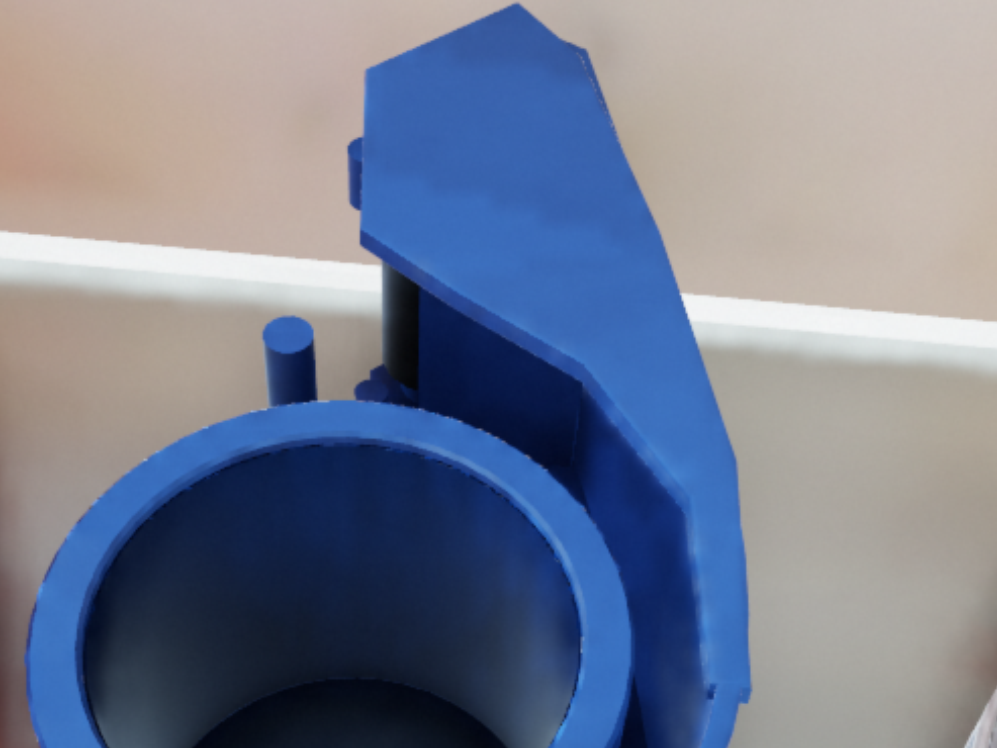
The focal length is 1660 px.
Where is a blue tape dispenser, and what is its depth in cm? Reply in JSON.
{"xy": [358, 540], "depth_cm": 24.1}
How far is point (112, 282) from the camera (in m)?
0.326
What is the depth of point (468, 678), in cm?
26.0
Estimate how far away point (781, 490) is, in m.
0.303
